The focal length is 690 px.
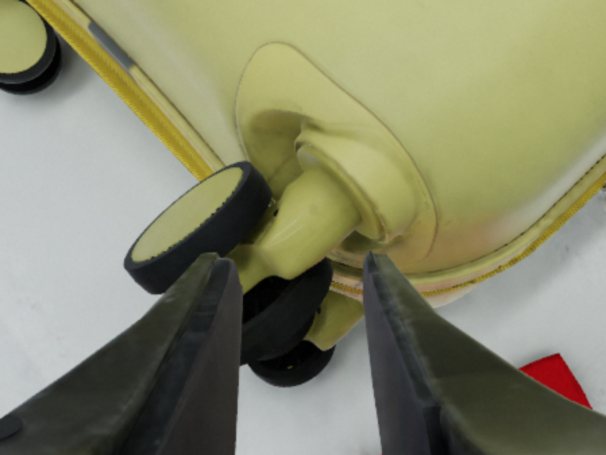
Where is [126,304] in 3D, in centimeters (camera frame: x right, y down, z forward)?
(-10.8, 4.7, 42.6)

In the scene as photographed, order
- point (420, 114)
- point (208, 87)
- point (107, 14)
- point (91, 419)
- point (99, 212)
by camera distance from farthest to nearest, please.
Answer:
point (99, 212) > point (107, 14) > point (208, 87) > point (420, 114) > point (91, 419)

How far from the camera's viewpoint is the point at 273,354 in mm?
352

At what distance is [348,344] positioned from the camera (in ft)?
1.336

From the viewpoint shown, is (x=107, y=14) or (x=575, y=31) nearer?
(x=575, y=31)

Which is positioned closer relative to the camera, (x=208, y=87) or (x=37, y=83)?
(x=208, y=87)

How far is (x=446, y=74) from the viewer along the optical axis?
20.1 cm

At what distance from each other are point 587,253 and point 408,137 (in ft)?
0.845

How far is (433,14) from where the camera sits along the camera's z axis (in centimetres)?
20.3

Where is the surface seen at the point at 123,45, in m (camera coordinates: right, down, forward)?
(-0.079, -0.081, 0.311)

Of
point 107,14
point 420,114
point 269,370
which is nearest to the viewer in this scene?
point 420,114

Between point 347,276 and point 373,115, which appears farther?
point 347,276

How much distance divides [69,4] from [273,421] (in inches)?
9.60

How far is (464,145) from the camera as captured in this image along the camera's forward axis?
20.6 cm

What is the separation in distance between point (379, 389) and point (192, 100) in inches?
7.15

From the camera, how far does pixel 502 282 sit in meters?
0.412

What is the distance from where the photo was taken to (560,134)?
0.710 feet

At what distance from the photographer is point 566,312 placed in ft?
1.324

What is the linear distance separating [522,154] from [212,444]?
0.477 ft

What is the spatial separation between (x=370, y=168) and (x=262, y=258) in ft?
0.150

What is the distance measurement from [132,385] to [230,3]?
16.4 centimetres

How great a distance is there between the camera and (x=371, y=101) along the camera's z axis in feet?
0.669

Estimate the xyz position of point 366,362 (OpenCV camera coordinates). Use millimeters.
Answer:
(38, 80, 403)
